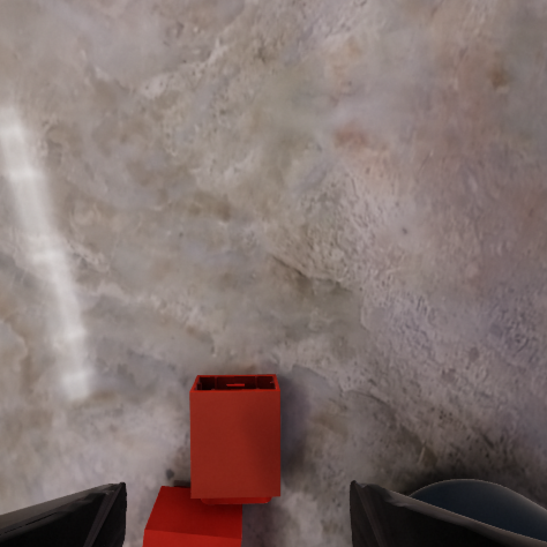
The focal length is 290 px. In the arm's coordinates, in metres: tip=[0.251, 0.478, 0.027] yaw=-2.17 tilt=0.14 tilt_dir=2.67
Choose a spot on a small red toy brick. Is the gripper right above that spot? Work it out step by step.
Small red toy brick: pixel (250, 435)
Going straight down, the gripper lands at: (242, 417)
Offset right in the image ≈ 0.003 m
Offset up in the image ≈ -0.006 m
Image right, in the arm's axes = (cos(yaw), sin(yaw)) = (cos(-2.17), sin(-2.17)) = (-0.564, -0.826)
Image up, in the arm's axes = (-sin(yaw), cos(yaw)) = (0.826, -0.564)
Move = offset right * image right + offset up * image up = 0.003 * (-0.564, -0.826) + (-0.006) * (0.826, -0.564) = (-0.007, 0.001) m
New position = tip + move = (0.251, 0.478) + (-0.007, 0.001) = (0.244, 0.479) m
Distance to move = sqrt((-0.007)^2 + 0.001^2) = 0.007 m
Lined up (within 0.02 m)? 0.007 < 0.02, so yes
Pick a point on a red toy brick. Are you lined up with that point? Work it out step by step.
Red toy brick: pixel (204, 545)
Going straight down, the gripper lands at: (242, 417)
Offset right in the image ≈ -0.012 m
Offset up in the image ≈ -0.037 m
Image right, in the arm's axes = (cos(yaw), sin(yaw)) = (cos(-2.17), sin(-2.17)) = (-0.564, -0.826)
Image up, in the arm's axes = (-sin(yaw), cos(yaw)) = (0.826, -0.564)
Move = offset right * image right + offset up * image up = -0.012 * (-0.564, -0.826) + (-0.037) * (0.826, -0.564) = (-0.024, 0.031) m
New position = tip + move = (0.251, 0.478) + (-0.024, 0.031) = (0.227, 0.509) m
Distance to move = sqrt((-0.024)^2 + 0.031^2) = 0.039 m
Lined up (within 0.02 m)? 0.039 >= 0.02, so no
